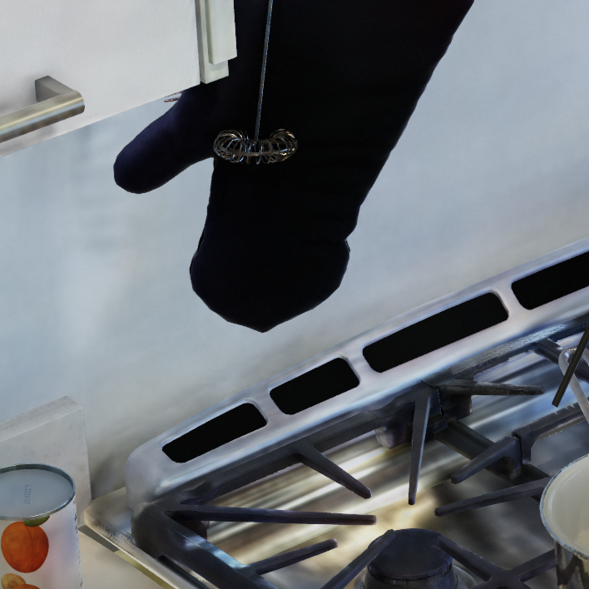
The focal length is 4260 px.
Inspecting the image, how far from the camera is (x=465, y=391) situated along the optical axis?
329.8 centimetres

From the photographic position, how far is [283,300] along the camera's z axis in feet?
9.420

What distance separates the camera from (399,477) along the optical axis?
3310 millimetres

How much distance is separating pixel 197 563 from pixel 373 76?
0.481 metres

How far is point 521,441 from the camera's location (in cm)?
322.9

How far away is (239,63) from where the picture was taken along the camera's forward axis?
9.141ft

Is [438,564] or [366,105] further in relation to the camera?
[438,564]

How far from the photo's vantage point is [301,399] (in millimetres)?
3269

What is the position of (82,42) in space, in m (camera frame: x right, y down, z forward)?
(-0.133, -0.158, 2.675)

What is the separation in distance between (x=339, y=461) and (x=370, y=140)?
0.515 m

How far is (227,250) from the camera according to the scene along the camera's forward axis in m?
2.855

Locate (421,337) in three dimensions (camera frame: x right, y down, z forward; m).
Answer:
(0.099, 0.034, 3.331)

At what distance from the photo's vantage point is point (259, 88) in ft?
9.115

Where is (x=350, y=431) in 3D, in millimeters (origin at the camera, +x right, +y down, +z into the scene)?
(43, 105, 3252)

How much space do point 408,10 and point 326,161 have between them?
12.4 cm

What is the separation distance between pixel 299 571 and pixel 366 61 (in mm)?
559

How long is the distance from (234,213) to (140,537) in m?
0.403

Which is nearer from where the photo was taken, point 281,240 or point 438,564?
point 281,240

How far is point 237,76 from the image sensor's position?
109.84 inches

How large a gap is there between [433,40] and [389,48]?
0.094ft
